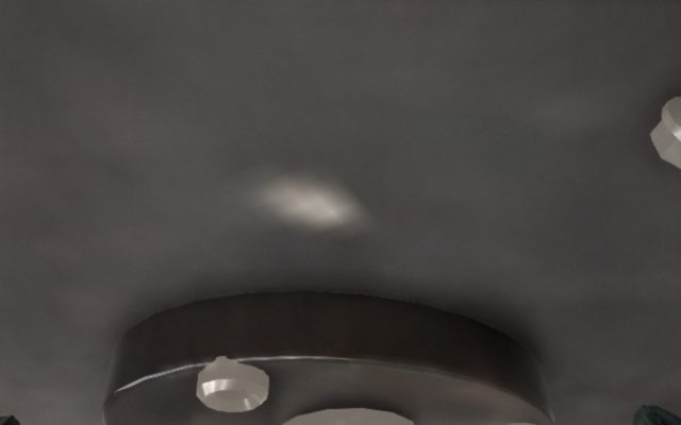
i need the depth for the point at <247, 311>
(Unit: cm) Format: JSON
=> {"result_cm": 8}
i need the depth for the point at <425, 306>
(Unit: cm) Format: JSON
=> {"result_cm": 9}
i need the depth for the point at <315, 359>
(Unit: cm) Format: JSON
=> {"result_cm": 8}
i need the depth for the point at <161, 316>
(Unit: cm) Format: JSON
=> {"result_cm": 9}
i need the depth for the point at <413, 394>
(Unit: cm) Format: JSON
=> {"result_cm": 9}
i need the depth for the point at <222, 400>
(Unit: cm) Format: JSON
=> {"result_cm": 8}
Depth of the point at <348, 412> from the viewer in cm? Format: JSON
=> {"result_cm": 9}
